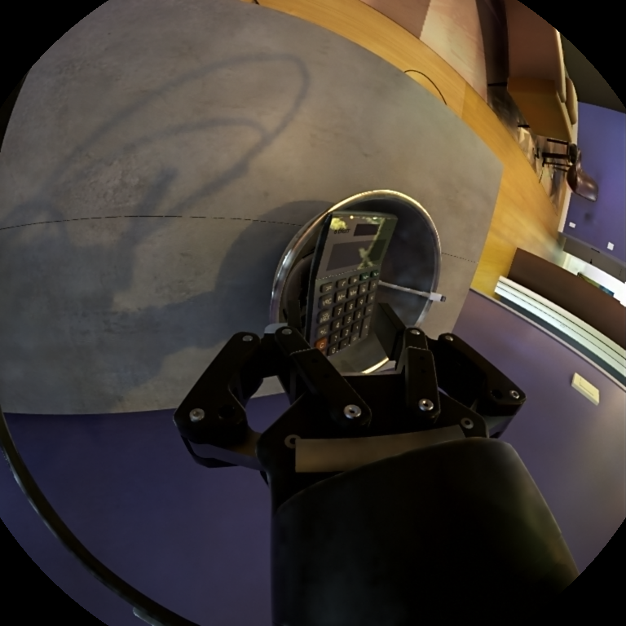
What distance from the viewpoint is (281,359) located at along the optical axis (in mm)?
120

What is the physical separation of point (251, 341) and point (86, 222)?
184 mm

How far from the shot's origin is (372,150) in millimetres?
237

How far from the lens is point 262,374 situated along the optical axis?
11.9cm

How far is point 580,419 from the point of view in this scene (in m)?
0.342

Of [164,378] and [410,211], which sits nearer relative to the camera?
[410,211]

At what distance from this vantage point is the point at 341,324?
0.235m

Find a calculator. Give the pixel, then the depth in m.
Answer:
(351, 271), 0.220 m

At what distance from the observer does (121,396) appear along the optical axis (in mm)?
227

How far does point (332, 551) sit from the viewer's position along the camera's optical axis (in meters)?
0.030

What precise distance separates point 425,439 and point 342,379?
35 mm

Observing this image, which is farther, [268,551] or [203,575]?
[268,551]

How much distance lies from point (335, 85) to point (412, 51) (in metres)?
1.429

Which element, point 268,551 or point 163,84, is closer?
point 163,84

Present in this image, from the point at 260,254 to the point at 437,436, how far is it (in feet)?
0.705

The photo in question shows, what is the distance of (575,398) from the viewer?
41.6cm

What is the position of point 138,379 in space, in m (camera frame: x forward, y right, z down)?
(0.230, -0.191, 0.073)

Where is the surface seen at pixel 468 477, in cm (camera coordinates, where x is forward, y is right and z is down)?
(3.3, 2.7, 2.9)
